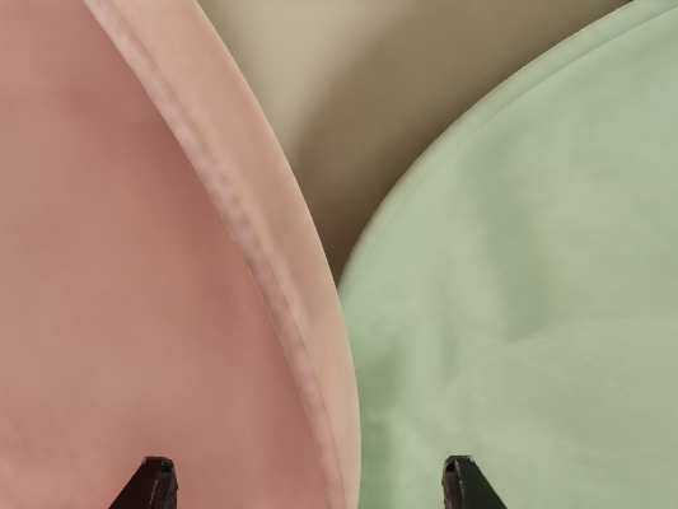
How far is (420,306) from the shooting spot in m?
0.14

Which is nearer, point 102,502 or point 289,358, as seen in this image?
point 289,358

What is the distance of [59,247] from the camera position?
16.5 cm

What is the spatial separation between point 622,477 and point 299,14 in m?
0.10

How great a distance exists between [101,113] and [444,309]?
0.06 meters

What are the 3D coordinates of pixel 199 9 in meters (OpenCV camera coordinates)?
(-0.014, -0.025, 0.100)

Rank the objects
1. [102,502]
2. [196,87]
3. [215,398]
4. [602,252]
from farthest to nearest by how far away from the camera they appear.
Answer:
1. [102,502]
2. [215,398]
3. [602,252]
4. [196,87]

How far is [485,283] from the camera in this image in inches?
5.69

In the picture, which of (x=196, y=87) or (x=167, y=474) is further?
(x=167, y=474)

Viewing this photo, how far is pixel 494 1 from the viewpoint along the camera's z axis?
0.13m

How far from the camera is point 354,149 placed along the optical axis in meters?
0.15

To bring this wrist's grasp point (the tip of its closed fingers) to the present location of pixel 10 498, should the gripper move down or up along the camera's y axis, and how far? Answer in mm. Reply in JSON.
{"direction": "down", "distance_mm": 30}

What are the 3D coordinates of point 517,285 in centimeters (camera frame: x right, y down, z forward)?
(2.6, 0.5, 14.5)

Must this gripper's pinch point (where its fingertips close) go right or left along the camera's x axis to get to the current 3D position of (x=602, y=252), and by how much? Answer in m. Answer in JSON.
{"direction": "right", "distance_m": 0.039}

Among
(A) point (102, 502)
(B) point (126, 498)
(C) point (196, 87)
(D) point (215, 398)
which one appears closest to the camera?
(C) point (196, 87)

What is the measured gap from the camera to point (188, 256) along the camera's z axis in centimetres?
14.4

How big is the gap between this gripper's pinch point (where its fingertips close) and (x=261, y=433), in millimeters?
39

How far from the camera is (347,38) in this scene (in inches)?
5.47

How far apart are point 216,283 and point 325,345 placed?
44 mm

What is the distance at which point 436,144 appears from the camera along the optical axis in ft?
0.35

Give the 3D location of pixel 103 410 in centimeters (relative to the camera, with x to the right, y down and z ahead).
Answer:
(-4.7, 3.1, 19.4)

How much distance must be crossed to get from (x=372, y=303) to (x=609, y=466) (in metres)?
0.06

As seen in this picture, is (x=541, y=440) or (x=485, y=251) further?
(x=541, y=440)

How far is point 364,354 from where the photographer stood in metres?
0.14

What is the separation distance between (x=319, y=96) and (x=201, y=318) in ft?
0.13

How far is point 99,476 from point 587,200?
0.422 feet

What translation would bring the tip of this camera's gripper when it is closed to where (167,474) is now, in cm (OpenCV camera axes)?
(-1.9, 0.0, -0.4)
